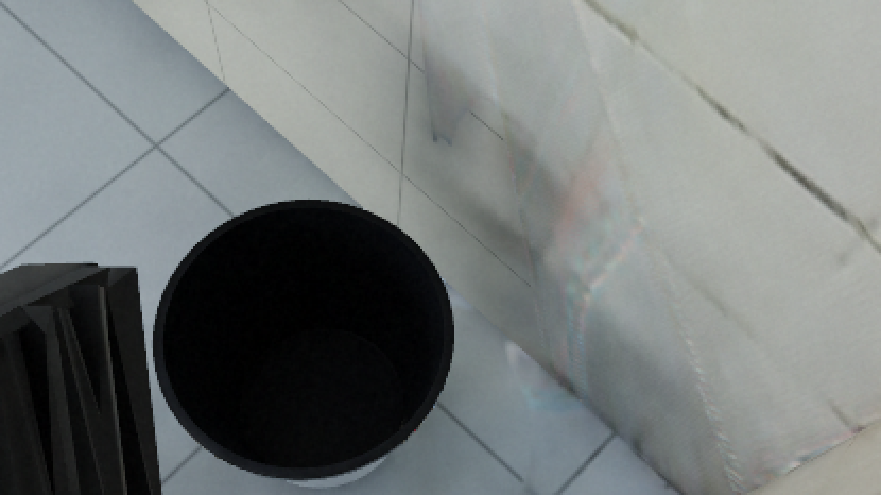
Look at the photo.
Input: Edge to edge, how wide is the black bucket at 253,362?
Output: 1.0 feet
Input: Can you tell how far the black bucket at 253,362 is from the camera?
Output: 4.3 feet
